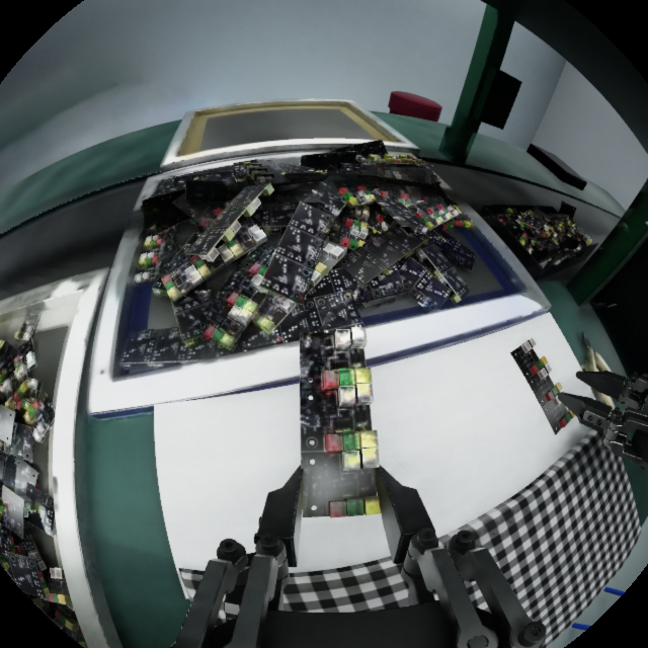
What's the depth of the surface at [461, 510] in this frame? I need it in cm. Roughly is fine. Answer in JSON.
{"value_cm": 17}
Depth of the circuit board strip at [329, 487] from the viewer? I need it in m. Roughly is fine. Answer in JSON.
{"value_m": 0.12}
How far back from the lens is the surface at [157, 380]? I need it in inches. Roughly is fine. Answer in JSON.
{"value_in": 8}
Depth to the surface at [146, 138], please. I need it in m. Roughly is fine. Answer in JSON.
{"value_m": 0.51}
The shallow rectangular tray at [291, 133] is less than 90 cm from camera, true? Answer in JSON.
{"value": true}
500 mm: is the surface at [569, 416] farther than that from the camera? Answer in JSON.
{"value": false}
